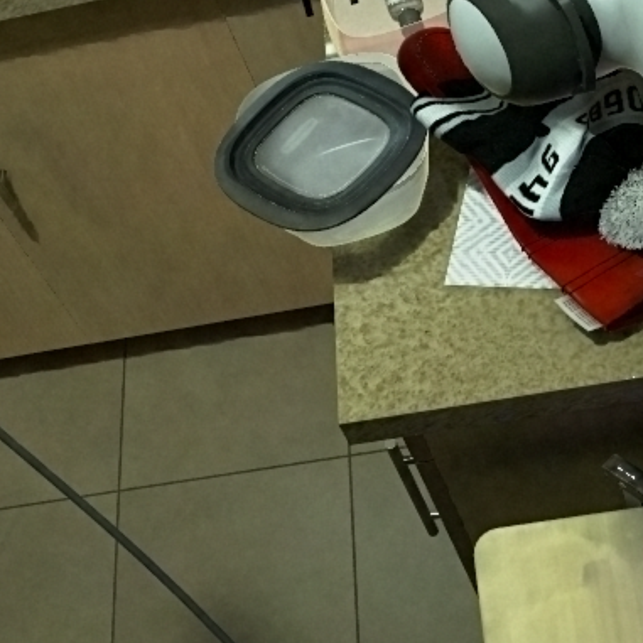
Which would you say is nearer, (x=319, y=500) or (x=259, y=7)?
(x=259, y=7)

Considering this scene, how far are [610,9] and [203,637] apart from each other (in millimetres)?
1495

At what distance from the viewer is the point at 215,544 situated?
7.699ft

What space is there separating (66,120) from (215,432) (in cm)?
60.0

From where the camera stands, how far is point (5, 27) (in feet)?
6.231

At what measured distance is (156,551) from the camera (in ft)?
7.762

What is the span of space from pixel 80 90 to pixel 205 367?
635 millimetres

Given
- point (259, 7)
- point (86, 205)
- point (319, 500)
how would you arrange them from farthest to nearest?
point (319, 500), point (86, 205), point (259, 7)

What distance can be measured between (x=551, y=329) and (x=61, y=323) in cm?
118.5

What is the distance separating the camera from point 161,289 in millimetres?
2365

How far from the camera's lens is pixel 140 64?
1.960 metres

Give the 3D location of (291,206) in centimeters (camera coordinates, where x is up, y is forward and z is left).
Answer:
(9.9, 141.4, 2.6)

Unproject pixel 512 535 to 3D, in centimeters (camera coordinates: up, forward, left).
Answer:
(-17.5, 135.4, -15.6)

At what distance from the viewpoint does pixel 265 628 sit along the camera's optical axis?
88.90 inches

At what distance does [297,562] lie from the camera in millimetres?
2297

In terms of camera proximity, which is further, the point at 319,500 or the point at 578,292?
the point at 319,500

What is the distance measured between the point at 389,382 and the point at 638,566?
0.854 ft

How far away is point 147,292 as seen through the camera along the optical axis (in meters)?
2.371

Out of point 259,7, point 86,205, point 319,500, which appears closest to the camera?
point 259,7

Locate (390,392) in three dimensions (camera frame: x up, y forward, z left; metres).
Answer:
(-0.060, 1.407, -0.059)

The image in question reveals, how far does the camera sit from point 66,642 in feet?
7.634

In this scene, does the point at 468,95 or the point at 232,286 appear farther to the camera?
the point at 232,286

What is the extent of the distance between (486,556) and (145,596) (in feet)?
3.515
